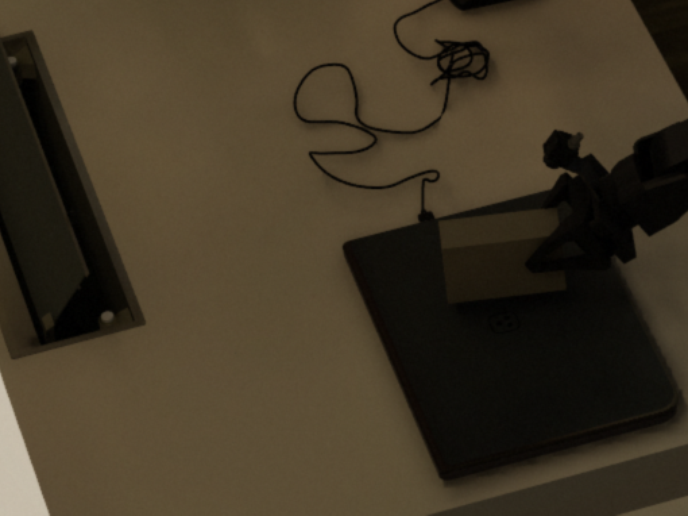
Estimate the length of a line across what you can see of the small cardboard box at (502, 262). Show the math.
Real span: about 8.3 cm
Endpoints: (497, 213), (507, 297)
Span in the image = sqrt((507 - 497)^2 + (297 - 213)^2) = 85 px
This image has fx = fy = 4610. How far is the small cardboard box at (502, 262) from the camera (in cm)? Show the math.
Depth = focal length * real span / span in the image = 4610 * 8.3 / 85 = 450.2 cm
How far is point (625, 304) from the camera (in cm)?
450.9
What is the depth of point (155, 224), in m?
4.686
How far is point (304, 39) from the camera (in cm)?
489.7
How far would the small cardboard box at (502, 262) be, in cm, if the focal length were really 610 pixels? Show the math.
Depth = focal length * real span / span in the image = 610 * 8.3 / 85 = 59.6 cm
